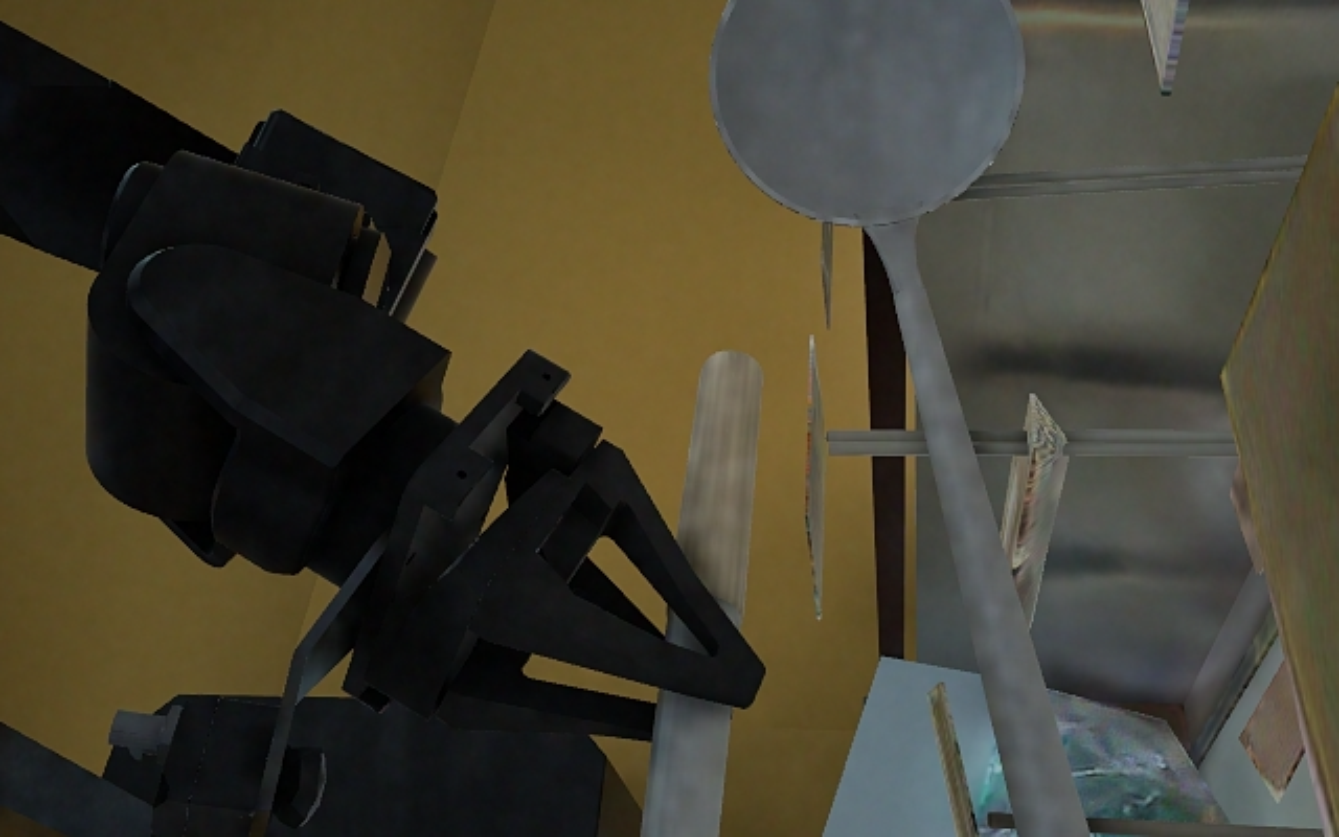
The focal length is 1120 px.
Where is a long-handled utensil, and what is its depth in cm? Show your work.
Location: (712, 536)
Edges: (684, 486), (752, 492)
Apparent size = sqrt((752 - 684)**2 + (492 - 486)**2) = 68 px
True size ~ 2.2 cm
Depth = focal length * true size / apparent size = 1120 * 2.2 / 68 = 36.2 cm
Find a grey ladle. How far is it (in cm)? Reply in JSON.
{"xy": [898, 91], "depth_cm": 48.8}
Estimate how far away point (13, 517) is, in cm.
190.2
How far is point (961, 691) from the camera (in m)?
1.09
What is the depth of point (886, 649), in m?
1.11
